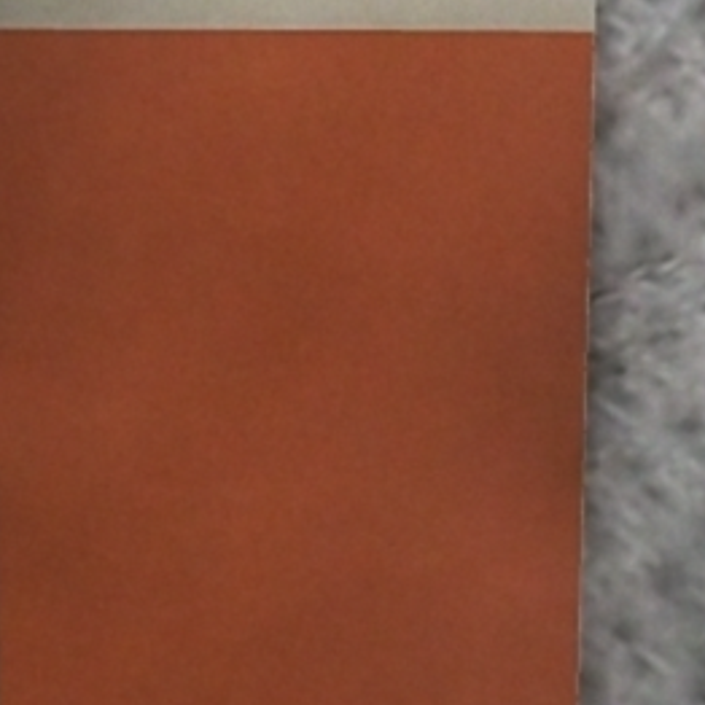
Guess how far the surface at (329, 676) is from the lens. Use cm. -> 16.3 cm
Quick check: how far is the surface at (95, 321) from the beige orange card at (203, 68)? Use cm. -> 3.0 cm
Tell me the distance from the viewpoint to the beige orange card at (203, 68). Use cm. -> 15.0 cm
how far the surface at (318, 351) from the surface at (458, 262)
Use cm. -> 1.8 cm
